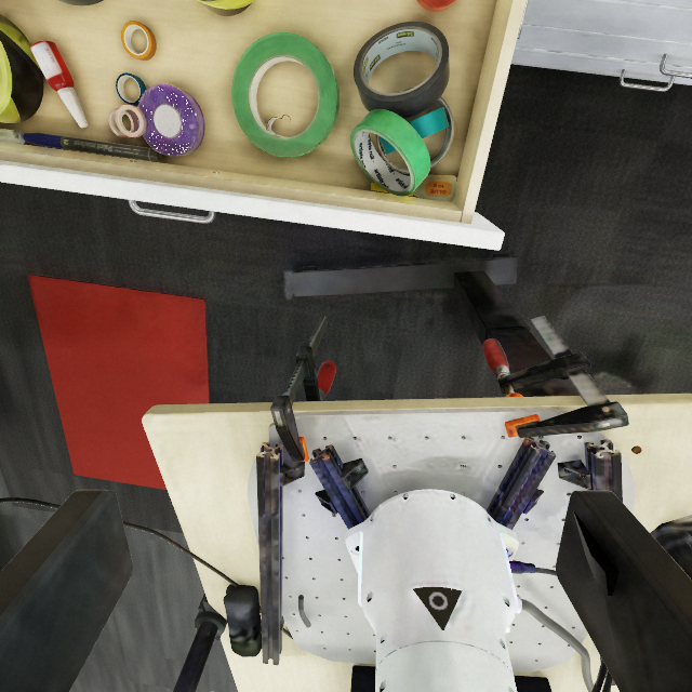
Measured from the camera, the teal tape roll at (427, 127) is 411 mm away.
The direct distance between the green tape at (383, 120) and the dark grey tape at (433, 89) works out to 55 mm.
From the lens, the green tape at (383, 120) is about 402 mm away.
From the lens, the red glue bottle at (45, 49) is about 456 mm away.
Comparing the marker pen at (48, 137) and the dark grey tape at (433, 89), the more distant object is the marker pen.
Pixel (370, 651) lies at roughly 630 mm from the camera.
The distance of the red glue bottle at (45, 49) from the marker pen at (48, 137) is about 94 mm.
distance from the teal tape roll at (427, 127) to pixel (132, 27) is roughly 345 mm
